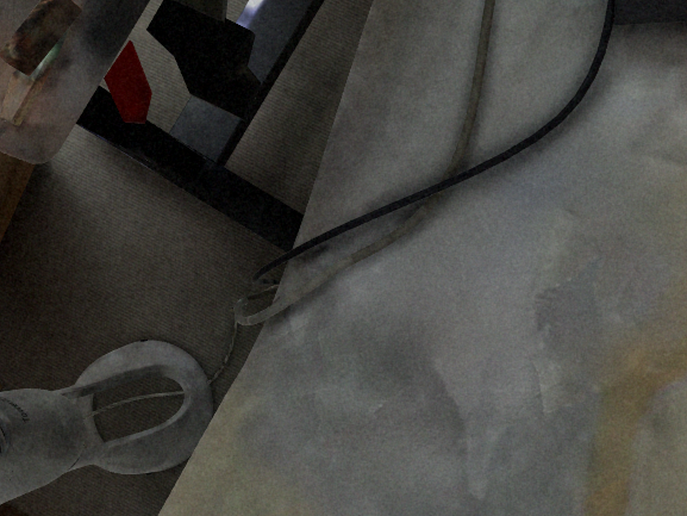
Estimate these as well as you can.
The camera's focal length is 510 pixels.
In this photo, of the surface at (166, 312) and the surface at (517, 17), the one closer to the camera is the surface at (517, 17).
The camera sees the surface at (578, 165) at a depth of 28 cm.
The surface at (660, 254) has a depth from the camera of 26 cm.
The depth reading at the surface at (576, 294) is 27 cm.
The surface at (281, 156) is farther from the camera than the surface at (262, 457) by 75 cm.
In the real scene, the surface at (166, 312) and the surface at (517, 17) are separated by 90 cm, point to point.
